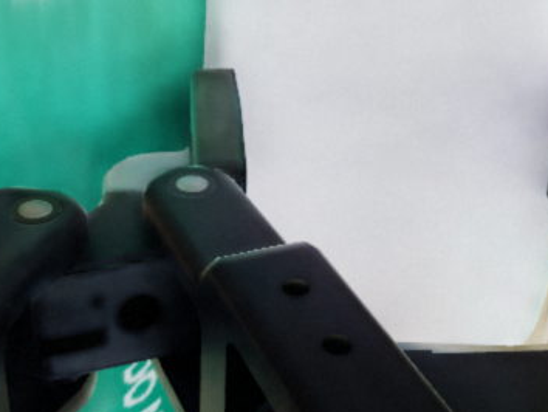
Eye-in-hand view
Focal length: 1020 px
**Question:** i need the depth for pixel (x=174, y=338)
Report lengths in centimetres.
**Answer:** Estimated at 12.6 centimetres.

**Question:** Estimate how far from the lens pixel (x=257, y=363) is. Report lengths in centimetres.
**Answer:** About 9.3 centimetres from the camera.

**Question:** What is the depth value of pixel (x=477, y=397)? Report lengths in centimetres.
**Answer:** About 9.6 centimetres from the camera.

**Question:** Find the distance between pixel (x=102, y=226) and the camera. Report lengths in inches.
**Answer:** It's about 4.9 inches away.

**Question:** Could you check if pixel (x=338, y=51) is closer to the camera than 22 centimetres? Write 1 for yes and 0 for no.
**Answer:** 1

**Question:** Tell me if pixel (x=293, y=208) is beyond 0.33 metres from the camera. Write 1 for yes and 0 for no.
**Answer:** 0

